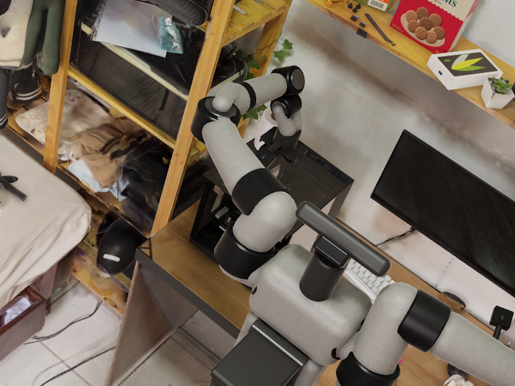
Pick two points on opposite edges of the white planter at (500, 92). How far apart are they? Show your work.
Real size ≈ 6.5 cm
Endpoints: (481, 92), (512, 92)
Apparent size = 512 - 481 = 31 px
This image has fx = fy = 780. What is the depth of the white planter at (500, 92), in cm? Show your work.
Distance from the camera = focal length * real size / apparent size = 780 * 6.5 / 31 = 163.5 cm
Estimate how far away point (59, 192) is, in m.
2.394
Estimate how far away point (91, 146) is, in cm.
242.6
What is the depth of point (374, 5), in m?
1.816
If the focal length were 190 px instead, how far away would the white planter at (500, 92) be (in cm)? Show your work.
Distance from the camera = focal length * real size / apparent size = 190 * 6.5 / 31 = 39.8 cm
